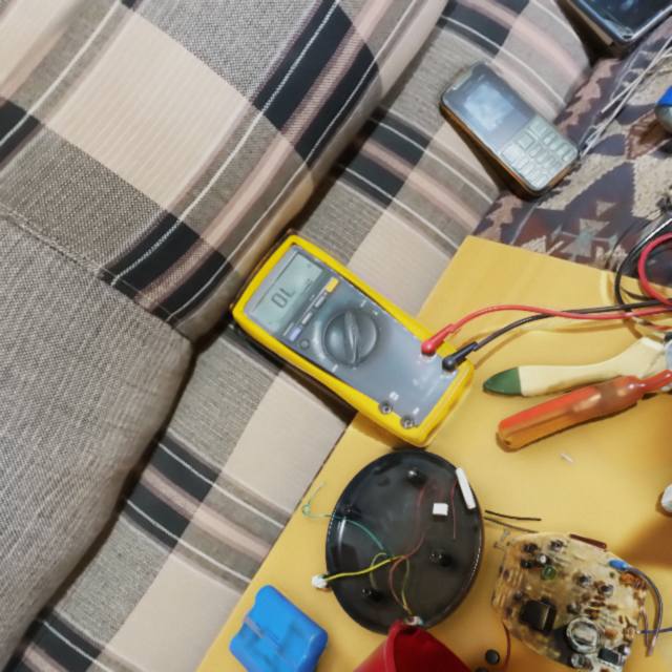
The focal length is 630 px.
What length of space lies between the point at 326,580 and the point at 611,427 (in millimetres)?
211

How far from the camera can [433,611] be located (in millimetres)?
388

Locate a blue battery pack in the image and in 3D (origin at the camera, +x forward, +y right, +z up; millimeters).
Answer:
(277, 642), at (428, -40, -209)

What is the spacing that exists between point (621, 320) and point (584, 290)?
36mm

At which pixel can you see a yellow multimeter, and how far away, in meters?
(339,343), 0.453 meters

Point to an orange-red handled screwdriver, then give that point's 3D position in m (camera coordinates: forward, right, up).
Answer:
(548, 415), at (0.384, 0.130, -0.049)

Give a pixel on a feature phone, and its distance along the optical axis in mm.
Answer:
[538,167], 500 mm

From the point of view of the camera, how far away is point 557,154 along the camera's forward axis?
1.634 ft

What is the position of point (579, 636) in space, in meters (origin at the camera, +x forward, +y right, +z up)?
(0.318, 0.123, -0.153)

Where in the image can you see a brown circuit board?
(566, 591)

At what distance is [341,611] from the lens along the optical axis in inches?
16.95

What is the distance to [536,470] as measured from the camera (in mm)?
393

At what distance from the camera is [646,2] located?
1.672 ft

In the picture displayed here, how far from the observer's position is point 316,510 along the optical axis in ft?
1.587

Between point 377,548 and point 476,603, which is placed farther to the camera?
point 377,548

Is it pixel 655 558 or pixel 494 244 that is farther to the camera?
pixel 494 244

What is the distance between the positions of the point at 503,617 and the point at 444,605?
3.9 cm

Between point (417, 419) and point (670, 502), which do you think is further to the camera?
point (417, 419)

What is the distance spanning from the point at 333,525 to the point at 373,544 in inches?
1.35

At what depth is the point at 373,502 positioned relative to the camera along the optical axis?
1.483 feet

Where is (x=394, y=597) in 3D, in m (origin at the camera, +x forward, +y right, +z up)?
(0.408, 0.038, -0.170)

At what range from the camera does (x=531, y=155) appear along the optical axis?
501mm
